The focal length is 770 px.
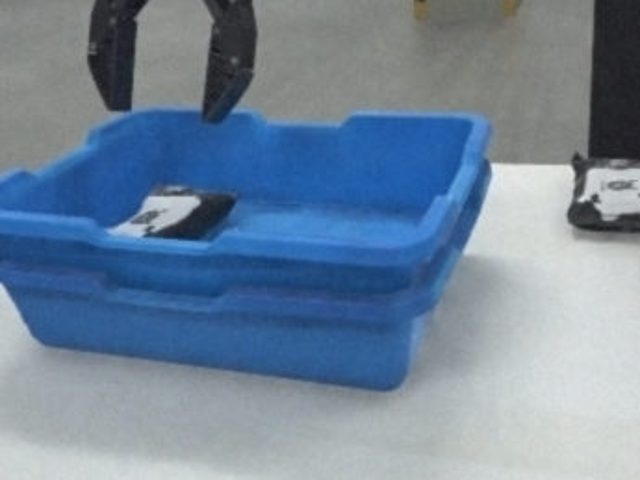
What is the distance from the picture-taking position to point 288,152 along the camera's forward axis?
2.099 feet

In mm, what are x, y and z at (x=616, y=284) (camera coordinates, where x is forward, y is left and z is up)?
(550, -214, -32)

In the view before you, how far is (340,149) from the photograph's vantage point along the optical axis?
2.039 ft

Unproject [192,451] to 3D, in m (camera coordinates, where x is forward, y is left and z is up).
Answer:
(0.440, 0.072, -0.119)

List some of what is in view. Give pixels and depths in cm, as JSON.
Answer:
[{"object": "blue bin", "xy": [234, 321], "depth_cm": 46.2}, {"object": "black packet", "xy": [592, 204], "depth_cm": 62.6}]

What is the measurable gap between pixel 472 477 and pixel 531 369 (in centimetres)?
10.0

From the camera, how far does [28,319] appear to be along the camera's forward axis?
535 mm

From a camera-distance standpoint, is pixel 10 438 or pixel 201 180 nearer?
pixel 10 438

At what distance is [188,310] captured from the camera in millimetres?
450

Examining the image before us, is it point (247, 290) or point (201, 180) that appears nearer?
point (247, 290)

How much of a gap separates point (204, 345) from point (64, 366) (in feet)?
0.373

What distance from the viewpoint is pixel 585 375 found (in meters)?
0.462

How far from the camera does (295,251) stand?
406mm

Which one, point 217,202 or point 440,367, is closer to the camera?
point 440,367

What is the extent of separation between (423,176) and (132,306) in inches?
9.71

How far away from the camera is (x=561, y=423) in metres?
0.427

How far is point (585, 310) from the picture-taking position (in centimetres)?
52.4

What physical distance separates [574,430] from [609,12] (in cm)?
79.6
